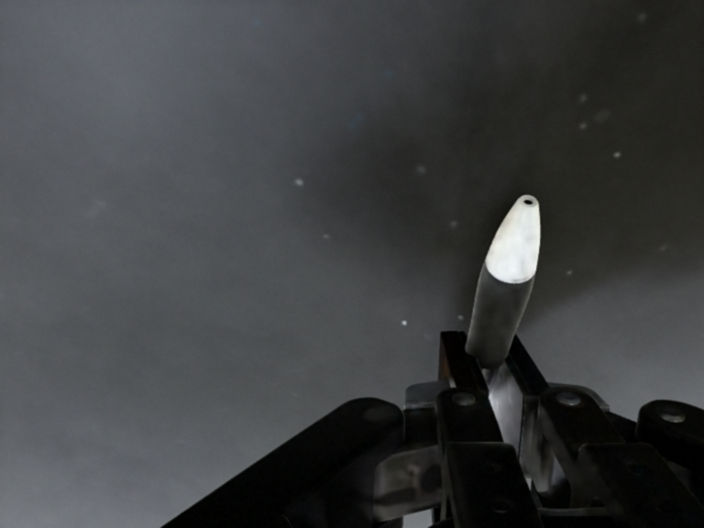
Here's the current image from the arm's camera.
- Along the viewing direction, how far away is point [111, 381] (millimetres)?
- 211 millimetres
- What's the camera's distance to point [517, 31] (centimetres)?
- 11.8 centimetres
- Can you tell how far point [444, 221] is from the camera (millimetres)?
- 155 millimetres
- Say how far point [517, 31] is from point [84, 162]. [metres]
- 0.100 metres
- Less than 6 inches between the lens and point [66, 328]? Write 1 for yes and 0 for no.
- 0
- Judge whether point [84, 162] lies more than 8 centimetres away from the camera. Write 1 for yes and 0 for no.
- 1
